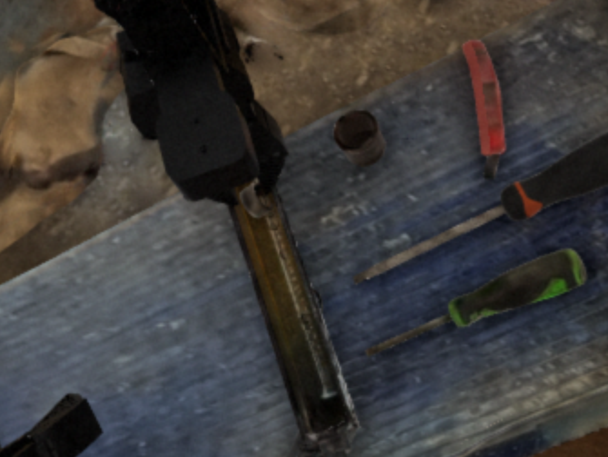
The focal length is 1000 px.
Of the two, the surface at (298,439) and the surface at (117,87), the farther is the surface at (117,87).
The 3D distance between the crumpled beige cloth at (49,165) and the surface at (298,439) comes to 40 centimetres.
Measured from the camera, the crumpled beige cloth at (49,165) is 96 centimetres away.
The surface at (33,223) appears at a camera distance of 96 centimetres.
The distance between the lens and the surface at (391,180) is 81 centimetres.
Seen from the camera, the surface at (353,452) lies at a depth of 74 centimetres.
